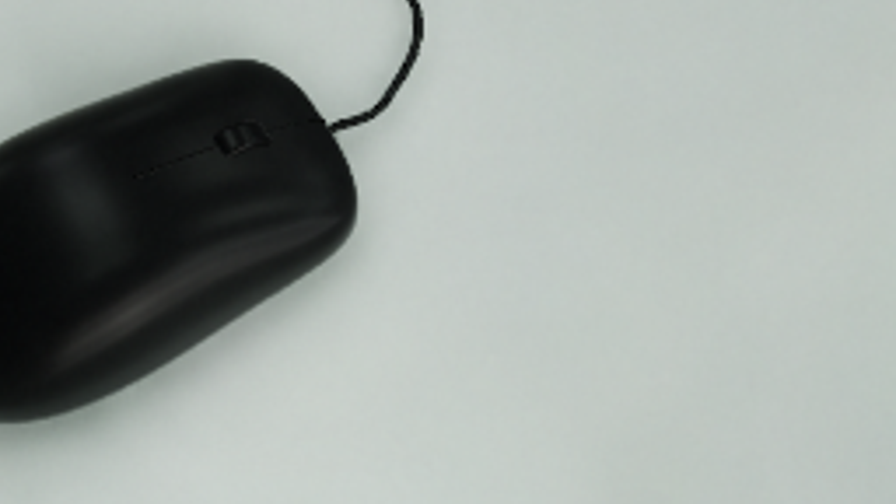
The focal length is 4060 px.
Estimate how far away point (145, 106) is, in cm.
92.9
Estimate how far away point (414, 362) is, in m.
0.93
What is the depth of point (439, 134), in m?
0.95
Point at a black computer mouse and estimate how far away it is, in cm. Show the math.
Position in the image: (8, 239)
Endpoints: (52, 117), (173, 359)
Size in the image = √((173 - 52)² + (359 - 117)²) = 271 px
Physical size ≈ 6.2 cm
Distance = focal length × physical size / size in the image = 4060 × 6.2 / 271 = 92.9 cm
